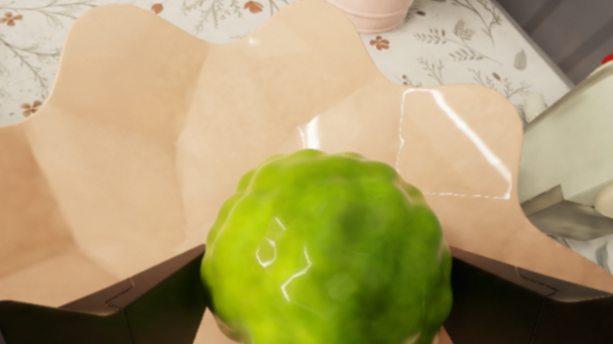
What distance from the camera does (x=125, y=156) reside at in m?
0.137

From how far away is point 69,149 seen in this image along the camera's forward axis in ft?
0.406

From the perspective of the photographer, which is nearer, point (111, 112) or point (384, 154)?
point (111, 112)

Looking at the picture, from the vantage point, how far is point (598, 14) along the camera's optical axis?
0.297m

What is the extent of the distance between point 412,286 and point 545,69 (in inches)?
12.20

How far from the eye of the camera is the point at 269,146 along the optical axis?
0.168 metres

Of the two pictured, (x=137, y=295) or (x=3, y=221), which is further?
(x=3, y=221)

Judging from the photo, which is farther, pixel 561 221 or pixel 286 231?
pixel 561 221

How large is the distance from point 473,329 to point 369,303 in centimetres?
3.8

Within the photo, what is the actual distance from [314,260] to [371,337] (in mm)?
21

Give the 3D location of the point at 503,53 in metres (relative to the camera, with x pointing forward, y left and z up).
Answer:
(0.290, -0.172, 0.099)

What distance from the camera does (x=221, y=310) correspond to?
0.232ft

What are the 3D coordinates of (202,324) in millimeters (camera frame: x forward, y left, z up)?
(128, 50, -74)

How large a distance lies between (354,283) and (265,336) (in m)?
0.025

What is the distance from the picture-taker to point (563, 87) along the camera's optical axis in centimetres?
27.9

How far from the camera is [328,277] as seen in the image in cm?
6.0

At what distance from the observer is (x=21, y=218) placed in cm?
10.7

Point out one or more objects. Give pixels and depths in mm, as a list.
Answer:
- green round fruit (377, 259): 62 mm
